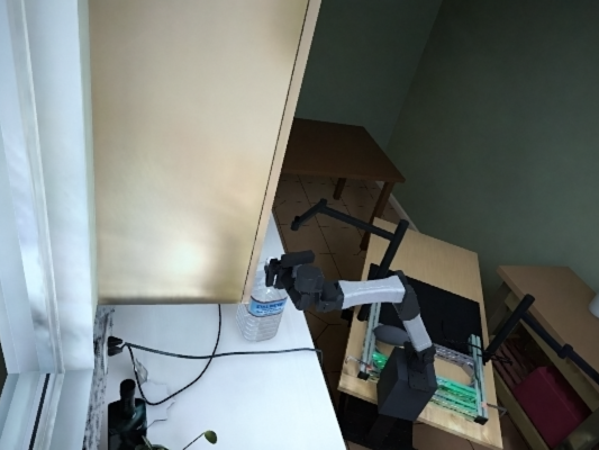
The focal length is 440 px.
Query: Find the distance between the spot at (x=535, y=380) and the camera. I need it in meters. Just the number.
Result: 2.21
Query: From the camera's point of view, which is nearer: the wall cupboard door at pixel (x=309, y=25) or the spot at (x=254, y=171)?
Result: wall cupboard door at pixel (x=309, y=25)
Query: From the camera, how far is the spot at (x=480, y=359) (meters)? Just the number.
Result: 1.87
